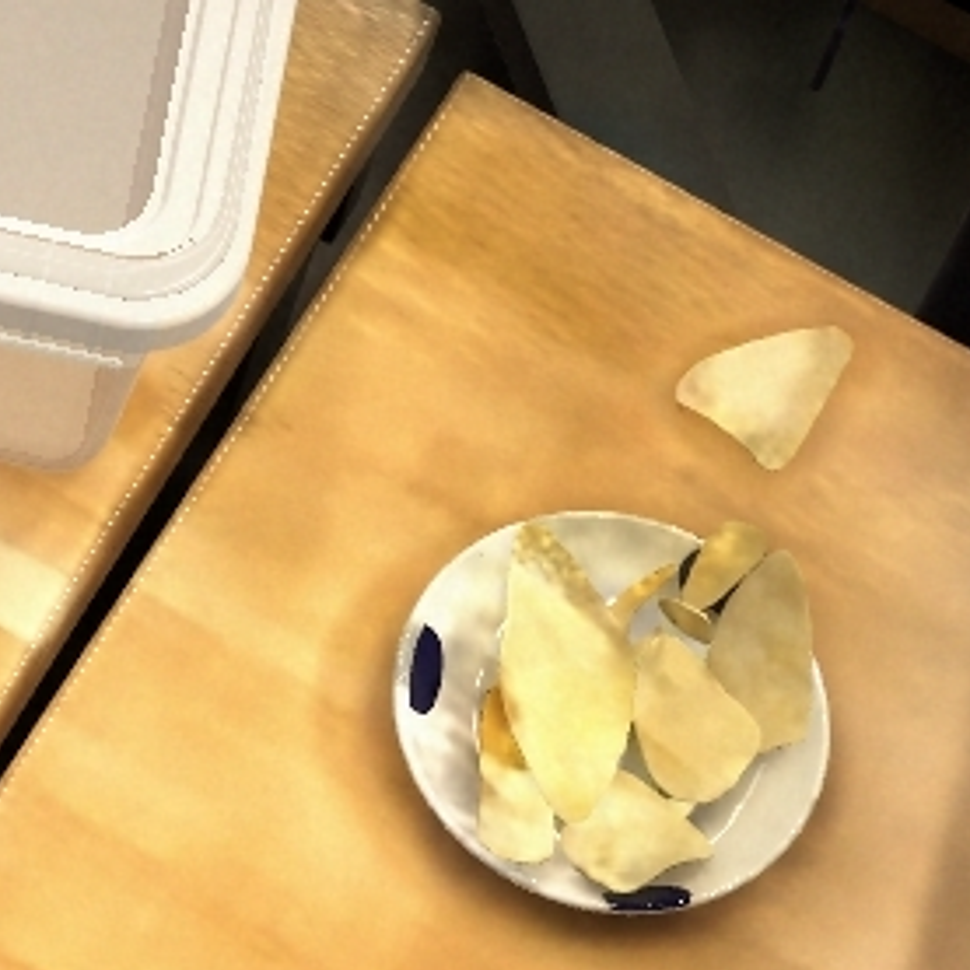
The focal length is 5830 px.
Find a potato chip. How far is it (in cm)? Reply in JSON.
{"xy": [765, 674], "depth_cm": 183.2}
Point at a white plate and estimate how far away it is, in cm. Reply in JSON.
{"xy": [446, 747], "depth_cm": 181.6}
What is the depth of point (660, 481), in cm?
188.2
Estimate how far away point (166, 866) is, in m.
1.803
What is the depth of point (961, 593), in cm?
187.6
